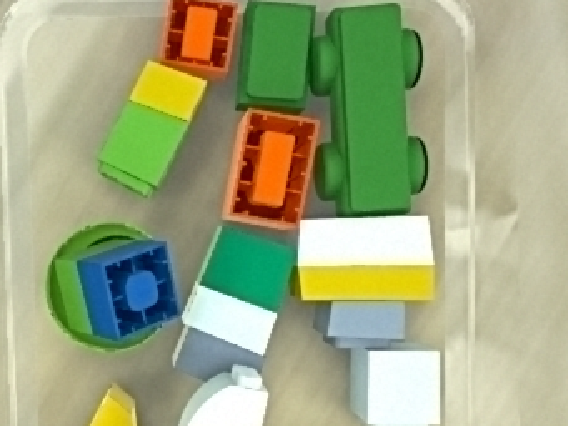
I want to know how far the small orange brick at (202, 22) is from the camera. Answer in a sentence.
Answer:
Along the camera's viewing axis, the small orange brick at (202, 22) is 33.3 cm out.
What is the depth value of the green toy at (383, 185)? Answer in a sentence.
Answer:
Along the camera's viewing axis, the green toy at (383, 185) is 33.1 cm out.
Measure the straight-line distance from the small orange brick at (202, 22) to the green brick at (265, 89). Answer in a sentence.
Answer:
The direct distance between the small orange brick at (202, 22) and the green brick at (265, 89) works out to 4.3 cm.
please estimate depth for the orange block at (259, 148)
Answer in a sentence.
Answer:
From the viewpoint of this photo, the orange block at (259, 148) is 31.8 cm away.
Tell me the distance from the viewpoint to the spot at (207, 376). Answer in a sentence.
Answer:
The z-distance from the camera to the spot at (207, 376) is 31.5 cm.
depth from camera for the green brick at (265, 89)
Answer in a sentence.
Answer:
In camera coordinates, the green brick at (265, 89) has a depth of 33.3 cm.
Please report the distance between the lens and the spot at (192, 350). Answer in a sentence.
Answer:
From the viewpoint of this photo, the spot at (192, 350) is 31.4 cm away.
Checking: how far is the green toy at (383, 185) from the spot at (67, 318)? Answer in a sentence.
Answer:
Taking depth into account, the green toy at (383, 185) and the spot at (67, 318) are 15.4 cm apart.
